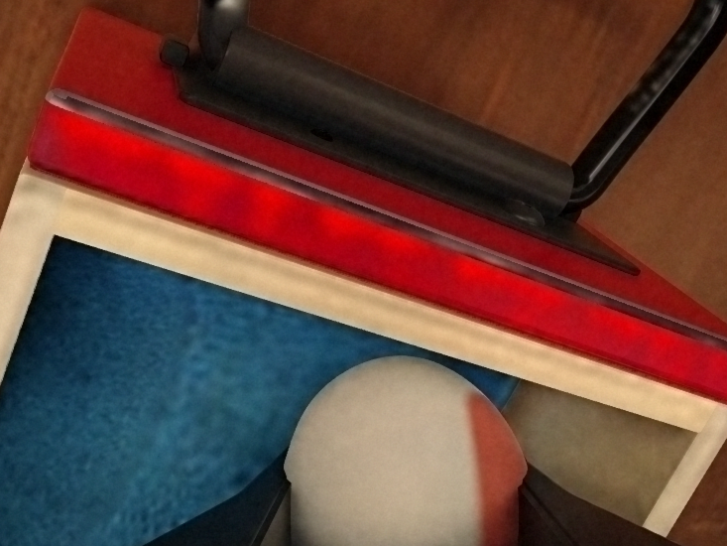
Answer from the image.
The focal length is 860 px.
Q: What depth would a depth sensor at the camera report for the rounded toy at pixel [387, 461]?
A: About 115 millimetres.
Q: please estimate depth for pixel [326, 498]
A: About 118 millimetres.
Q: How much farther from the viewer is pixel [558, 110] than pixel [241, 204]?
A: About 99 millimetres.
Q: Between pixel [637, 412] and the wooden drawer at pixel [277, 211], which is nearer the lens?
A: The wooden drawer at pixel [277, 211].
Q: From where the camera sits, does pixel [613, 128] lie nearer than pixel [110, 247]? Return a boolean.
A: False
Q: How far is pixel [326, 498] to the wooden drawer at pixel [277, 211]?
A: About 41 millimetres.
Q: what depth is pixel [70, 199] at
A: About 98 millimetres.
